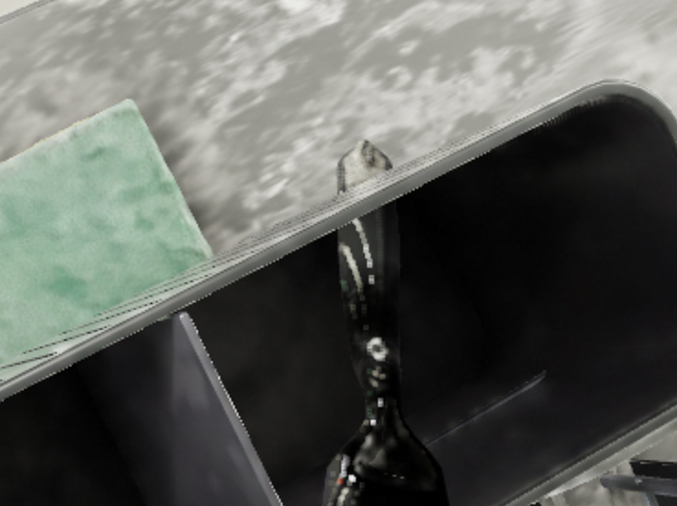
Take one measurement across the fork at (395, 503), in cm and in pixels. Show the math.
True span ≈ 2.2 cm
Opposite edges: (322, 503), (449, 503)
Span in the image = 449 - 322 = 127 px
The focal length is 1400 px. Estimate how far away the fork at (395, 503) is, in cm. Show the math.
Depth = focal length · true span / span in the image = 1400 · 2.2 / 127 = 24.3 cm
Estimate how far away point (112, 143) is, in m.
0.368
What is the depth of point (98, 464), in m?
0.326
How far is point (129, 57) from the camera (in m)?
0.387
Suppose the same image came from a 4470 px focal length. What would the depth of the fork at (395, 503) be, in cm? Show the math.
Depth = focal length · true span / span in the image = 4470 · 2.2 / 127 = 77.4 cm
